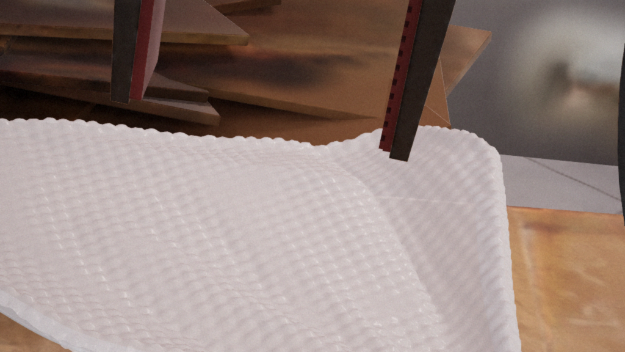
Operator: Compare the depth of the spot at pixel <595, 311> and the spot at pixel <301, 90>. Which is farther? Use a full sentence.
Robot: Of the spot at pixel <595, 311> and the spot at pixel <301, 90>, the camera is farther from the spot at pixel <301, 90>.
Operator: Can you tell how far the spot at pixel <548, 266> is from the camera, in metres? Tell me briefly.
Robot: The spot at pixel <548, 266> sits 1.23 metres from the camera.
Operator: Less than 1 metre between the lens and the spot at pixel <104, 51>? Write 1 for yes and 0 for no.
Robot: 0
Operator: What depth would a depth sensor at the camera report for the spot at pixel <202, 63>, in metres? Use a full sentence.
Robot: In this image, the depth of the spot at pixel <202, 63> is roughly 2.51 metres.
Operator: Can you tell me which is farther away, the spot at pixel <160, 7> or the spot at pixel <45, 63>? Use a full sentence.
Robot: Of the spot at pixel <160, 7> and the spot at pixel <45, 63>, the more remote from the camera is the spot at pixel <45, 63>.
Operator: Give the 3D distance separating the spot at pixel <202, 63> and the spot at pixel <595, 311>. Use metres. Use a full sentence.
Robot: Between the spot at pixel <202, 63> and the spot at pixel <595, 311>, the distance is 1.37 metres.
